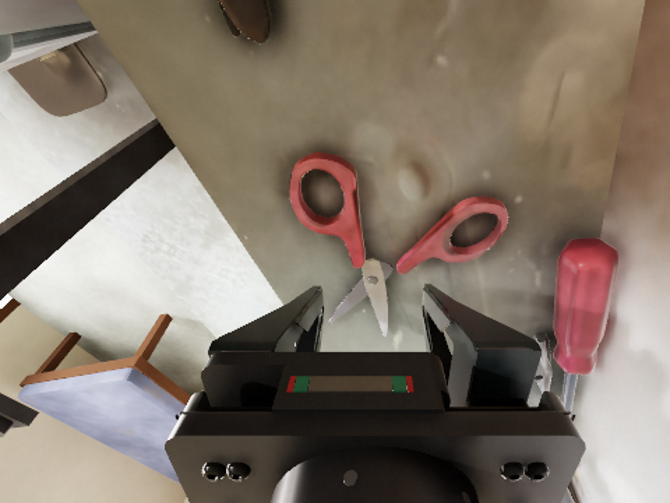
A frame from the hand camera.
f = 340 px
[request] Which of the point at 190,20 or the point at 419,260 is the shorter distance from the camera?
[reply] point at 190,20
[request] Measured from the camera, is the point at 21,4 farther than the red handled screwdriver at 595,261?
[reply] yes
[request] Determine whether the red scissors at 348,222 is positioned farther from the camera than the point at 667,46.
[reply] yes
